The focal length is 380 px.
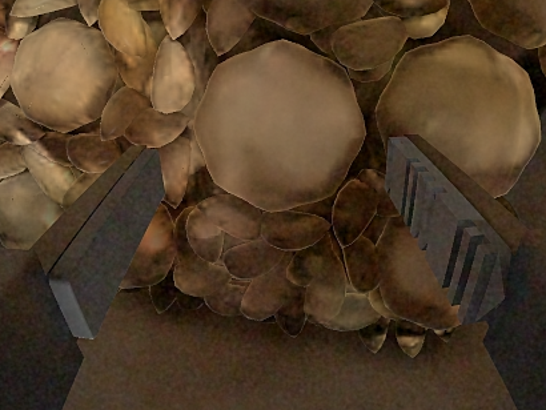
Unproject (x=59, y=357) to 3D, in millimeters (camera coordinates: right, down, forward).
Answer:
(-26, 20, 41)

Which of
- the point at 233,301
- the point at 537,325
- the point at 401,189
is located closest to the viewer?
the point at 537,325

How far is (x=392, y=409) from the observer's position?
123mm

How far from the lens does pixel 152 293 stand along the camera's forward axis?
146 millimetres

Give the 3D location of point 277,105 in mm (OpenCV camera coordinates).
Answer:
(1, -24, 89)

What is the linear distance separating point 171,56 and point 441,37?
77 millimetres

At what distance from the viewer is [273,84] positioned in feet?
0.293

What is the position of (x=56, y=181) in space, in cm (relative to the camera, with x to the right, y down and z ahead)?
(-7.8, -0.7, 12.3)

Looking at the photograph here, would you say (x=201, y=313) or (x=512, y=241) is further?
(x=201, y=313)

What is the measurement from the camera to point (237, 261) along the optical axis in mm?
126

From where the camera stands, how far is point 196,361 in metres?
0.136

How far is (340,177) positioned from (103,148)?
3.00 inches

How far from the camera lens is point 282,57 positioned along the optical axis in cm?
9.2

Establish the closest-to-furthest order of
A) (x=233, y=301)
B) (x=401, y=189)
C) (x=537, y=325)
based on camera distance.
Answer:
(x=537, y=325) < (x=401, y=189) < (x=233, y=301)

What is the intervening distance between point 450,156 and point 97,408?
13.5cm

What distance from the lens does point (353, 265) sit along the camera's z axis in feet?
0.403

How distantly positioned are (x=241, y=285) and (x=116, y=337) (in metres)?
0.055

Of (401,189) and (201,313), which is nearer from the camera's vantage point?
(401,189)

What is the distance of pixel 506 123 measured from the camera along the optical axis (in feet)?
0.256

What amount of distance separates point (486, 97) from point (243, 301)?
10.1 centimetres

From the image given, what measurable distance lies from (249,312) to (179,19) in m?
0.097

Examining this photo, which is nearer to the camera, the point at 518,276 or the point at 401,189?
the point at 518,276

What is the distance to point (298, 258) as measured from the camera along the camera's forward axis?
0.131 meters
